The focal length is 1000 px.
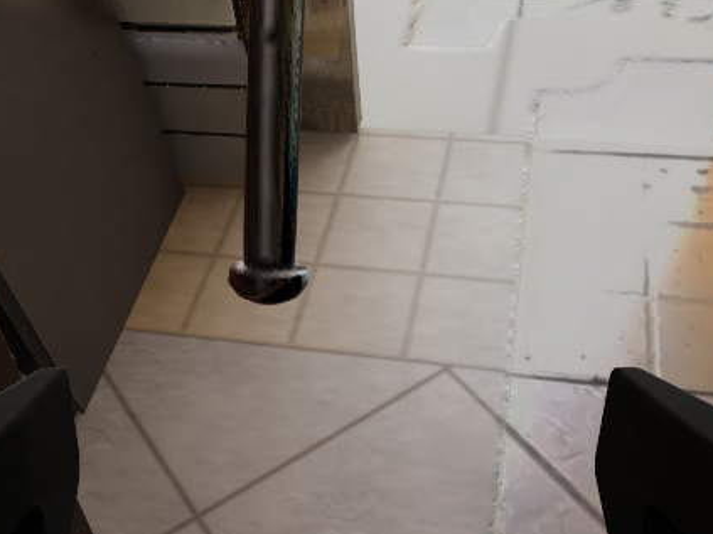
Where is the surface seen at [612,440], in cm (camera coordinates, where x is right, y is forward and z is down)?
(2.7, 10.6, 1.8)

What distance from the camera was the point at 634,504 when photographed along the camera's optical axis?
0.10 m

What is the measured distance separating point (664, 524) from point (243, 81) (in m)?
1.30

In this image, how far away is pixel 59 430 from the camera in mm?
100

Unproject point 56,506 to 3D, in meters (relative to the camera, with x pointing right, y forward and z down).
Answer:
(-0.030, 0.099, 0.024)

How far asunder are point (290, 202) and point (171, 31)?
1162 millimetres

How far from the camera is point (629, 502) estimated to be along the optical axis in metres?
0.10

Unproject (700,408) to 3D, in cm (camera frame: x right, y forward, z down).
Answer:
(3.0, 9.1, 1.2)

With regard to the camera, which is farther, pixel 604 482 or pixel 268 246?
pixel 268 246

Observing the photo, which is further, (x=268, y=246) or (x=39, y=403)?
(x=268, y=246)

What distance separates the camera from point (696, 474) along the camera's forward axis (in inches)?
3.33

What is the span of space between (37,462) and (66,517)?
1.4 centimetres

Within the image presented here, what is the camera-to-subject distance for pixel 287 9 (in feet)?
0.70

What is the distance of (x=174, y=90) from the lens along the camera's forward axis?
139.2 centimetres

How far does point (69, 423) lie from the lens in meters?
0.10

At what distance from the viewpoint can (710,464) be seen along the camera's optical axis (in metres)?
0.08

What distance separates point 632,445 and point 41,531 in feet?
0.19

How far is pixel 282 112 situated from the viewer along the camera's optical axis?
0.22 m

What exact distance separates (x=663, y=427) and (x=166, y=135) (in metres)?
1.41

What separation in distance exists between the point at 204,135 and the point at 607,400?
4.506 ft
